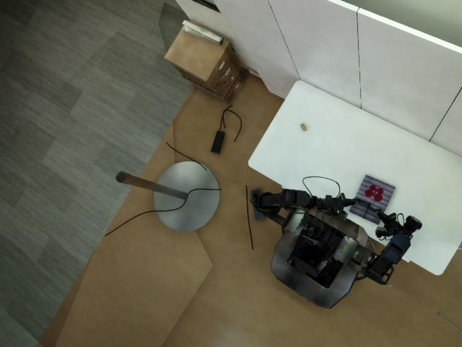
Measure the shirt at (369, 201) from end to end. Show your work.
True span ≈ 22.6 cm
Edges: (362, 218), (380, 180)
Apparent span = √((380 - 362)² + (218 - 180)²) = 42 px
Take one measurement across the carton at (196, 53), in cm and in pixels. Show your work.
True span ≈ 28.0 cm
Edges: (186, 72), (206, 36)
Apparent span = √((206 - 186)² + (72 - 36)²) = 41 px
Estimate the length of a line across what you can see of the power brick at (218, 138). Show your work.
True span ≈ 17.3 cm
Edges: (215, 152), (221, 131)
Apparent span = √((221 - 215)² + (152 - 131)²) = 22 px
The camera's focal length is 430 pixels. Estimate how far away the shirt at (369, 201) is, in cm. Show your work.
Depth = focal length × true span / apparent span = 430 × 22.6 / 42 = 231.4 cm
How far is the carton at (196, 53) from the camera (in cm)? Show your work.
Depth = focal length × true span / apparent span = 430 × 28.0 / 41 = 293.7 cm
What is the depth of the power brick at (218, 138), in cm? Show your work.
Depth = focal length × true span / apparent span = 430 × 17.3 / 22 = 338.1 cm
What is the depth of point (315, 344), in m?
3.01
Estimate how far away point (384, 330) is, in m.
2.89
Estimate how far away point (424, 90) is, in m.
1.73
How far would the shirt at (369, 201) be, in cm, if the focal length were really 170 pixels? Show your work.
Depth = focal length × true span / apparent span = 170 × 22.6 / 42 = 91.5 cm
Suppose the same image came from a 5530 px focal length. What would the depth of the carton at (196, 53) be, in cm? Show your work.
Depth = focal length × true span / apparent span = 5530 × 28.0 / 41 = 3776.6 cm
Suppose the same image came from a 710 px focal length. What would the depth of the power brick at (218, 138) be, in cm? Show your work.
Depth = focal length × true span / apparent span = 710 × 17.3 / 22 = 558.3 cm
